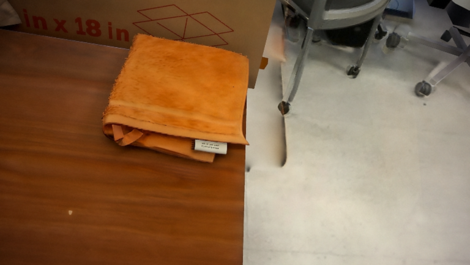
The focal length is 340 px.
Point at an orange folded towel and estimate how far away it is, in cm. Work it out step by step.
Pixel: (152, 96)
Endpoints: (113, 85), (243, 111)
Span in pixels = sqrt((243 - 113)^2 + (111 - 85)^2) = 133 px
Real span ≈ 16.9 cm
Depth = focal length * real span / span in pixels = 340 * 16.9 / 133 = 43.2 cm
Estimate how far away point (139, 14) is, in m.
0.510
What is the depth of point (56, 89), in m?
0.449
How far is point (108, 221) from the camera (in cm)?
36.1
